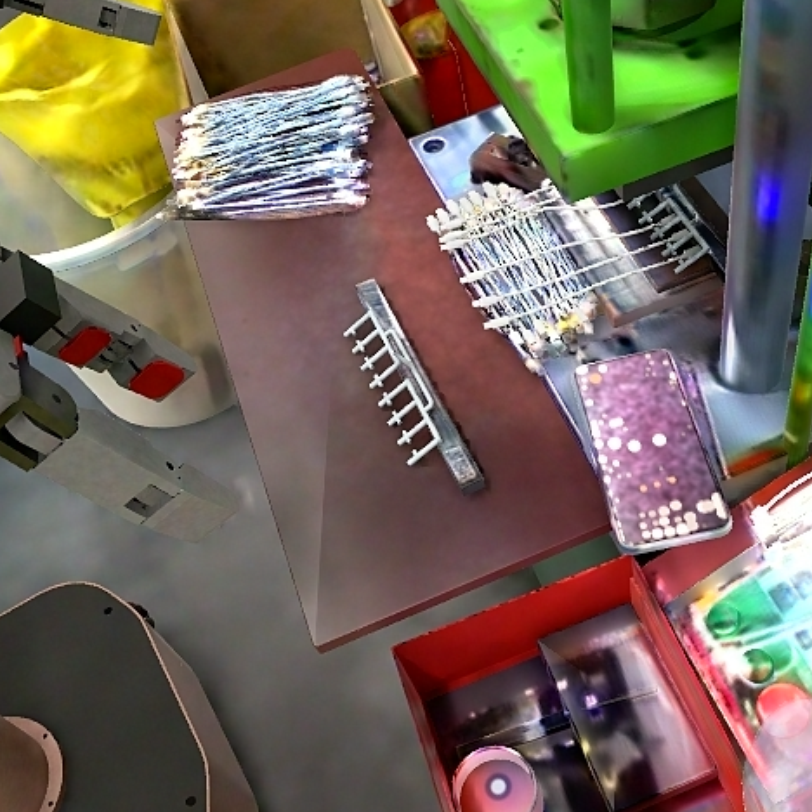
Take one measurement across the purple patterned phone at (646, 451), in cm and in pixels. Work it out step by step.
Real size: about 7.9 cm
Endpoints: (595, 466), (702, 436)
Apparent size = sqrt((702 - 595)^2 + (466 - 436)^2) = 111 px
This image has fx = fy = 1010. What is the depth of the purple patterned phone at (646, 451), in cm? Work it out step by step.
Depth = focal length * real size / apparent size = 1010 * 7.9 / 111 = 71.9 cm
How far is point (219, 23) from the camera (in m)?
1.437
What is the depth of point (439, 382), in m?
0.803
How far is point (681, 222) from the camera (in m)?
0.818
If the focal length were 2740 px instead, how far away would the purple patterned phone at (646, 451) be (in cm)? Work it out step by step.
Depth = focal length * real size / apparent size = 2740 * 7.9 / 111 = 195.0 cm
